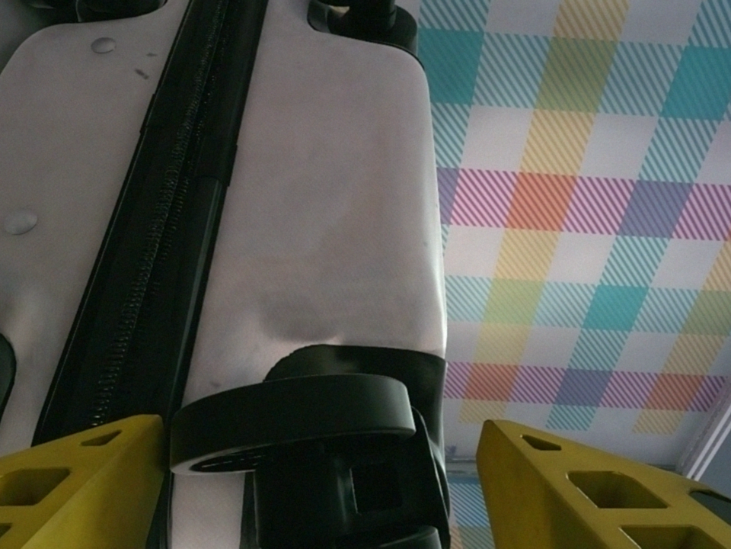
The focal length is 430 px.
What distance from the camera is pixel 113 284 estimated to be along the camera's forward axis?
0.128 metres

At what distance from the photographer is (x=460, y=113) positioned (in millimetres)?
604

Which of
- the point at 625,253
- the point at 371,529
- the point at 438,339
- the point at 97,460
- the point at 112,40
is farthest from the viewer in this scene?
the point at 625,253

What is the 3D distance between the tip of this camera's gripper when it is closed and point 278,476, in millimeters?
13

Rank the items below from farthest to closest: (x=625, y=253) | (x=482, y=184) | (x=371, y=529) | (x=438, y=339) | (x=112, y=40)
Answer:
(x=625, y=253), (x=482, y=184), (x=112, y=40), (x=438, y=339), (x=371, y=529)

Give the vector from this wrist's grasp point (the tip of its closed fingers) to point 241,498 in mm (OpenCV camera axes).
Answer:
(-28, 31, 30)

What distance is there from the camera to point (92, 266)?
13.5 centimetres

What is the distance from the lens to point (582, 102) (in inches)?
23.83

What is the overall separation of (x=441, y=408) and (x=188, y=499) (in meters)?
0.092

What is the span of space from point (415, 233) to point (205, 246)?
75 mm

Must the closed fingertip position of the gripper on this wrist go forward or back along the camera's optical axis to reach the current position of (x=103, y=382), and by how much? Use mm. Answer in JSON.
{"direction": "forward", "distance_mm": 21}

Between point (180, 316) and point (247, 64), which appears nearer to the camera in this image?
point (180, 316)

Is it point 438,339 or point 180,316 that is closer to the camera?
point 180,316

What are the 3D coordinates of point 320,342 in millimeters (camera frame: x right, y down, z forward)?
(-15, 23, 143)

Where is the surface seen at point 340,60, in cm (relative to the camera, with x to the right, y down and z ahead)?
(-1.2, -9.9, 19.7)

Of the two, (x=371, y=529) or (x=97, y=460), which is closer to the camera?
(x=97, y=460)

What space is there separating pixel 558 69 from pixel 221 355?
622 millimetres

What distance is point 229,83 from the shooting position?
0.178m

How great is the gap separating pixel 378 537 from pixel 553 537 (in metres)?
0.057

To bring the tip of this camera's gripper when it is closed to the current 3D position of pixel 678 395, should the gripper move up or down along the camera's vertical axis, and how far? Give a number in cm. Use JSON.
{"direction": "down", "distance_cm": 19.5}

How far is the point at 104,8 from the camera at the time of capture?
20.4 centimetres

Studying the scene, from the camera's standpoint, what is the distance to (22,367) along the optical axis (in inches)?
4.91

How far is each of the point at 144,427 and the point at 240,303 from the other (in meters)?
0.060

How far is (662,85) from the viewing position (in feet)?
1.966

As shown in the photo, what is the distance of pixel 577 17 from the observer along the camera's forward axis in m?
0.559

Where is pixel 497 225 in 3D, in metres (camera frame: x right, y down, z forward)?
(0.205, -0.077, 0.680)

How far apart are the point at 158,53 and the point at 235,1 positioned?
0.049 metres
